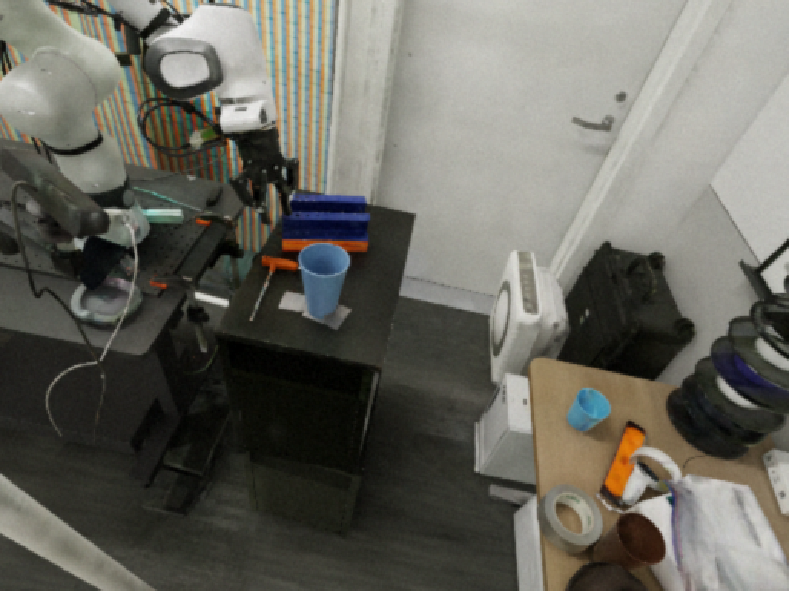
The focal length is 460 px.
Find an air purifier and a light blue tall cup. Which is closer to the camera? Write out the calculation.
Air purifier: at (530, 333), depth ≈ 174.5 cm
Light blue tall cup: at (330, 260), depth ≈ 87.9 cm
Compare the depths: 87.9 < 174.5
Answer: light blue tall cup
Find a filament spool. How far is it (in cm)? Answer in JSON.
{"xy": [769, 361], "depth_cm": 96.2}
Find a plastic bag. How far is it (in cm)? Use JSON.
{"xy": [739, 531], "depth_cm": 89.3}
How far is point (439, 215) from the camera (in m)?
2.143
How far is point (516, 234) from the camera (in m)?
2.143
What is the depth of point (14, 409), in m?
1.475
